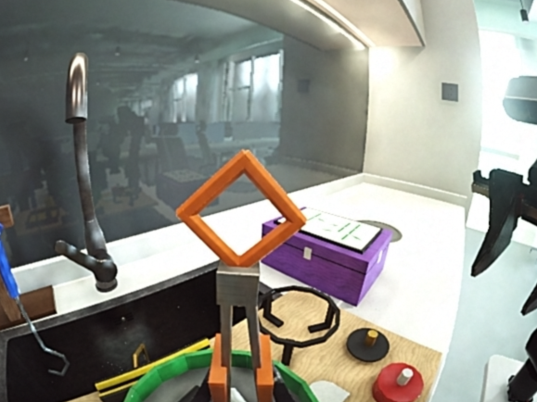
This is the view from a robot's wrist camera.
Relative to the hand, does the trivet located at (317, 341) fall on the left or right? -> Right
Which way, up or down in its own camera frame, should the end effector shift to point directly at the lid located at (402, 389)? -> Down
Would the gripper still be short of the lid located at (402, 389) after advancing 3 cm in the direction it points? (Y/N) -> Y
Which one is less far from the gripper tips: the hook or the white panel located at (340, 236)? -> The hook
What distance along the pointing axis separates the jaws from the chest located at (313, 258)? Measure in centimetres. -> 30.4 cm
